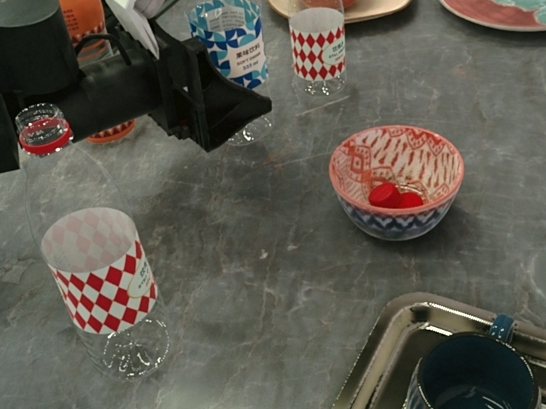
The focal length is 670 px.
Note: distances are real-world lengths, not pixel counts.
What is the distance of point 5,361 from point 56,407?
6.8cm

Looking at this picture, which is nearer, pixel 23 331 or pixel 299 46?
pixel 23 331

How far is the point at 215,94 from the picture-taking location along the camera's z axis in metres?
0.585

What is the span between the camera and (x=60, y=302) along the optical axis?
22.94 inches

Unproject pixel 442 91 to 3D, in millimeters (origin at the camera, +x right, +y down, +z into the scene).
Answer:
(192, -128, 749)

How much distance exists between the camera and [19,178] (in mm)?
717

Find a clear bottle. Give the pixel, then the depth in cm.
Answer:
(107, 291), 44.6 cm

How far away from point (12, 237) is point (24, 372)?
6.41 inches

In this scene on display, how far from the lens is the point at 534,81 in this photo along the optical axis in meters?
0.743

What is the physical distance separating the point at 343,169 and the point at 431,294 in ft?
0.479

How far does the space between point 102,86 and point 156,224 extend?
0.489 ft

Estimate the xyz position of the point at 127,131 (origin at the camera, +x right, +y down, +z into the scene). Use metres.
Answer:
(-0.160, -0.081, 0.744)

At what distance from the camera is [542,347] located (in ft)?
1.574

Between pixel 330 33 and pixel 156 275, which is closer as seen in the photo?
pixel 156 275

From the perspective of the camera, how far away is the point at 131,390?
1.673 ft

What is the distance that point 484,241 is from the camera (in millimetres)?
576

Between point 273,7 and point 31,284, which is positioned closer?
point 31,284

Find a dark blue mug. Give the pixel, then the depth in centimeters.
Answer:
[462,401], 46.1 centimeters

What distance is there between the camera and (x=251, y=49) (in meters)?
0.607
